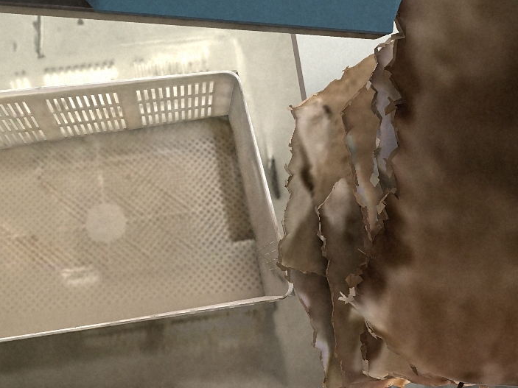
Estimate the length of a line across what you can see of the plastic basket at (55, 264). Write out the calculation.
Actual size ≈ 45.1 cm
Edge pixels: (58, 85), (94, 328)
Size in pixels = sqrt((94 - 58)^2 + (328 - 85)^2) = 246 px
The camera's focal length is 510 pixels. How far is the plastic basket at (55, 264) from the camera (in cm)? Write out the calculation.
Distance = focal length * actual size / size in pixels = 510 * 45.1 / 246 = 93.5 cm
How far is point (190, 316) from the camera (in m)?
0.96
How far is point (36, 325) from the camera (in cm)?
95.2
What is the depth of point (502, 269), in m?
0.11
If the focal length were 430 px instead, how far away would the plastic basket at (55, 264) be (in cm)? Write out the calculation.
Distance = focal length * actual size / size in pixels = 430 * 45.1 / 246 = 78.8 cm
